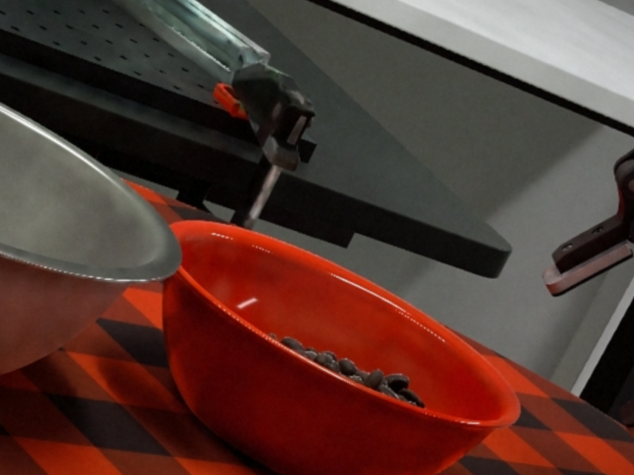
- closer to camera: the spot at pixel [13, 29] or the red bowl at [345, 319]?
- The red bowl at [345, 319].
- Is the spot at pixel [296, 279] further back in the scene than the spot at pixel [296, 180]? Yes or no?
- No.
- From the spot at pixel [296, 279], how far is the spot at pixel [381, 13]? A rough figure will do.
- 1.4 metres.
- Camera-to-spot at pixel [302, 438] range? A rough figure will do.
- 1.0 metres.
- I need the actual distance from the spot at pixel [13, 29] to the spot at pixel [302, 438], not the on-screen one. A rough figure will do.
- 0.5 metres.
